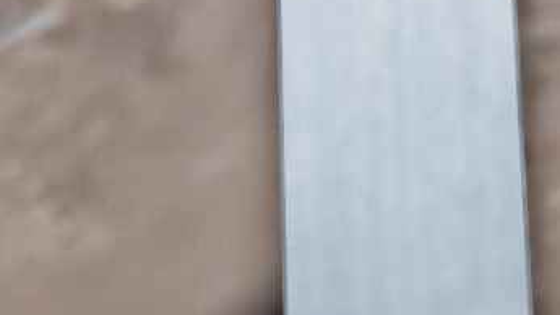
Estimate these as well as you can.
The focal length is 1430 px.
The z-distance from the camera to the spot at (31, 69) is 0.150 meters.
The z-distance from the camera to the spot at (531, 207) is 0.141 meters.
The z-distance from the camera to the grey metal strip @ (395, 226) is 0.139 meters.
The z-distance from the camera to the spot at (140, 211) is 0.146 meters.
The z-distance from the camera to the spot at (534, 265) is 0.140 meters.
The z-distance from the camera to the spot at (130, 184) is 0.147 meters.
